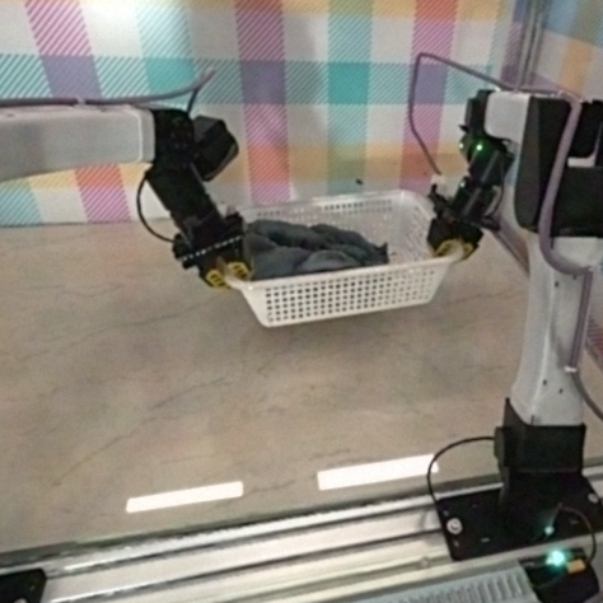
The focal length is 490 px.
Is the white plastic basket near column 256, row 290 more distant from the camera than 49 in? no
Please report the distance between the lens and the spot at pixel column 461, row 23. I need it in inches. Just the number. 36.6
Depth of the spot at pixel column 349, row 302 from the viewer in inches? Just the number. 29.1
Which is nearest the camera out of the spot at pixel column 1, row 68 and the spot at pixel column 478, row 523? spot at pixel column 478, row 523
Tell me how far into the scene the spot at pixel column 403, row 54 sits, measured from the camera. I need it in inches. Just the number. 38.0
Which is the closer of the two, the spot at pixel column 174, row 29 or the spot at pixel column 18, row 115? spot at pixel column 18, row 115
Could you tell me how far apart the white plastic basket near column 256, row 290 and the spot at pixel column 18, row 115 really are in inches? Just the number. 13.4
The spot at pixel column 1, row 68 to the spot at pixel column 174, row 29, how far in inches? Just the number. 12.4
